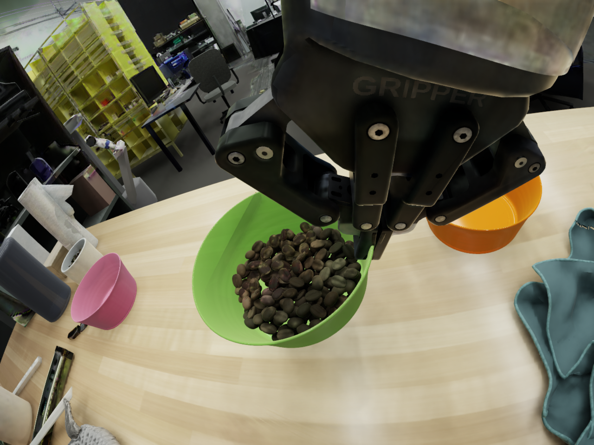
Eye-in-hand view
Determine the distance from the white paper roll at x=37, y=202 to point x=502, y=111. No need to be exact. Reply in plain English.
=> The white paper roll at x=37, y=202 and point x=502, y=111 sit about 67 centimeters from each other.
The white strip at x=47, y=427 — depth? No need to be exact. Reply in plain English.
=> The camera sees the white strip at x=47, y=427 at a depth of 21 centimeters.
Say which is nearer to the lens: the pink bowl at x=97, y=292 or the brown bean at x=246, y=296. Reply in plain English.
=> Between the pink bowl at x=97, y=292 and the brown bean at x=246, y=296, the one more in the foreground is the brown bean.
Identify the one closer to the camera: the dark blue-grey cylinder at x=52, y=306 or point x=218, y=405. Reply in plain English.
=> Measured from the camera, the closer of the dark blue-grey cylinder at x=52, y=306 and point x=218, y=405 is point x=218, y=405.
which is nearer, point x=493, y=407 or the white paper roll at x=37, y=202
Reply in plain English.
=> In the comparison between point x=493, y=407 and the white paper roll at x=37, y=202, the closer to the camera is point x=493, y=407.
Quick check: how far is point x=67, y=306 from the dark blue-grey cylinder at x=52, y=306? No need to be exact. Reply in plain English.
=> The straight-line distance between point x=67, y=306 and the dark blue-grey cylinder at x=52, y=306 is 4 centimeters.
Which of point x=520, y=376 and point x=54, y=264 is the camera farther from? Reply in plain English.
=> Looking at point x=520, y=376 and point x=54, y=264, the one further back is point x=54, y=264.
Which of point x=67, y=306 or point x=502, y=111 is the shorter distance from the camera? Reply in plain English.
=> Point x=67, y=306 and point x=502, y=111 differ in depth, and the closer of them is point x=502, y=111.
